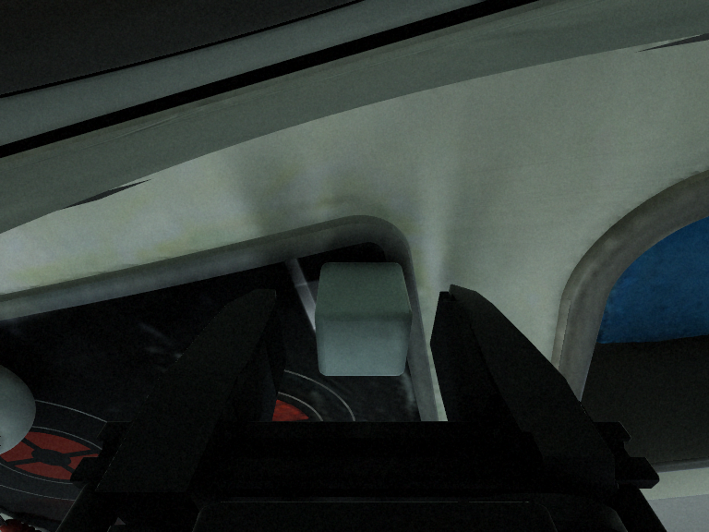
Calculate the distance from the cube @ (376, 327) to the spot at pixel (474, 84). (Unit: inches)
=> 2.5
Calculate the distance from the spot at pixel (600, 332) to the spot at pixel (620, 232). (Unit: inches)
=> 5.7
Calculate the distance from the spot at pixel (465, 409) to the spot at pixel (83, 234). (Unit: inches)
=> 4.6
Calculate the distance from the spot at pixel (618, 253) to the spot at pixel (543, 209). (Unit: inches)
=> 1.1
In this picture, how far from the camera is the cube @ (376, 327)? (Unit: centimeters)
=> 8.0
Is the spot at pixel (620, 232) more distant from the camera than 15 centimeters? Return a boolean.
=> false
